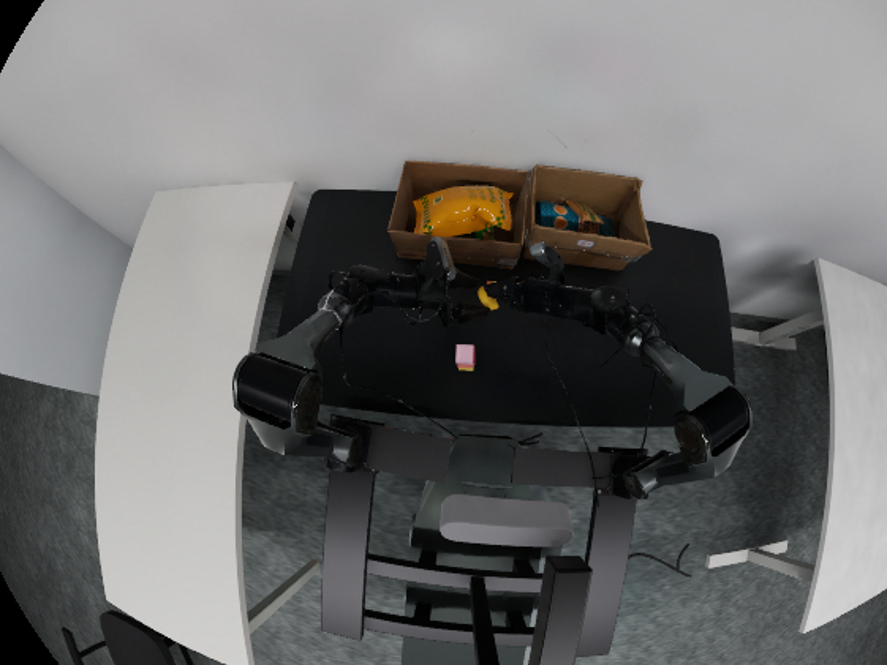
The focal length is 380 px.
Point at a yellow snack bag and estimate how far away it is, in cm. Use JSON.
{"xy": [478, 214], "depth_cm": 79.1}
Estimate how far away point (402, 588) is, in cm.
135.9
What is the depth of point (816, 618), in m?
0.73
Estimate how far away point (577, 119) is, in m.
0.72
